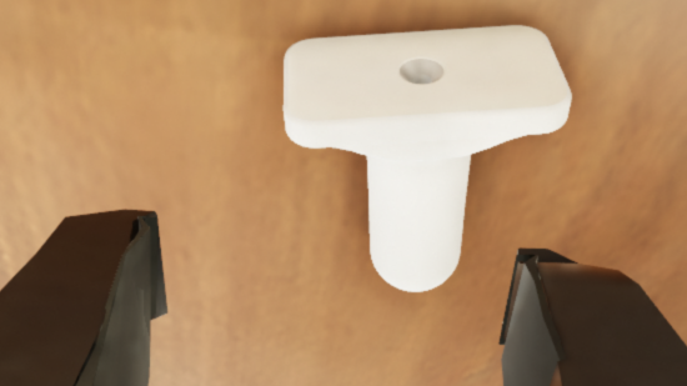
the spot at pixel (429, 39) left/right of gripper ... right
lateral gap from the fingertips to the spot at pixel (506, 14) ... 0.031 meters to the right
the spot at pixel (506, 14) distance from lens ... 0.136 meters
the spot at pixel (429, 39) forward distance from tips along the gripper's axis ... 0.045 meters
